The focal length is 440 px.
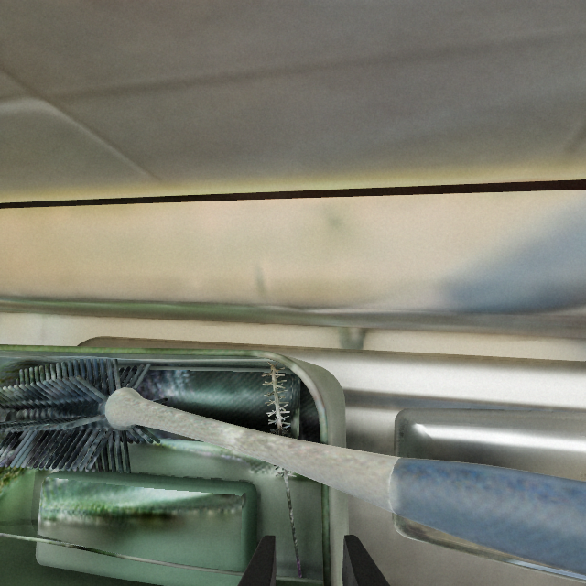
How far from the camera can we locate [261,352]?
12.6cm

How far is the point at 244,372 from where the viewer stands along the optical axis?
19.6 cm

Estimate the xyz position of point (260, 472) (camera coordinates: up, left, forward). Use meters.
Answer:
(-0.082, 0.015, 0.199)

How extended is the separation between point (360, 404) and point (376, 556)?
66 mm

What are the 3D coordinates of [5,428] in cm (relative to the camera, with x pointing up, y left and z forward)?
(-5.6, 11.9, 18.2)

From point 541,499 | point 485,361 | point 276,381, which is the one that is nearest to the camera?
point 541,499

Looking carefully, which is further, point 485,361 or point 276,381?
point 485,361

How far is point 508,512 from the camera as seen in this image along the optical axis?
78 millimetres

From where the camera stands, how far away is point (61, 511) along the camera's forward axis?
0.200m

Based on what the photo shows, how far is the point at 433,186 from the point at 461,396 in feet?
0.313

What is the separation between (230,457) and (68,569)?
8.6 centimetres

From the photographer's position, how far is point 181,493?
187 mm

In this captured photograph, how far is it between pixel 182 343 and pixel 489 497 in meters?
0.180

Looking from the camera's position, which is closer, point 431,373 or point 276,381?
point 276,381

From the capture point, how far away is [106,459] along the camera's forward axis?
186 millimetres

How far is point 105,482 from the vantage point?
0.649 ft

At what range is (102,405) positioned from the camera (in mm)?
179
